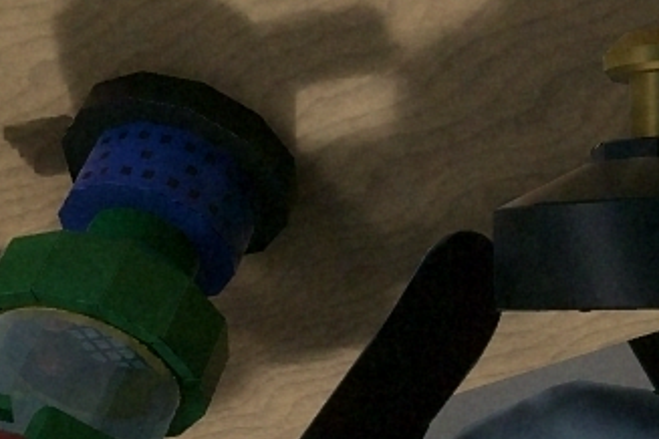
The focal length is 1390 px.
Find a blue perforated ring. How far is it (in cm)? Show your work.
Pixel: (162, 186)
Edge pixels: (86, 161), (249, 238)
Span in pixels = √((249 − 86)² + (238 − 161)²) = 180 px
Actual span ≈ 4.7 cm
Distance = focal length × actual span ÷ span in pixels = 1390 × 4.7 ÷ 180 = 36.3 cm
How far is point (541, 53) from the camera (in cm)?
34.0
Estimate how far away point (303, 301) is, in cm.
44.0
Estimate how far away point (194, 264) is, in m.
0.37
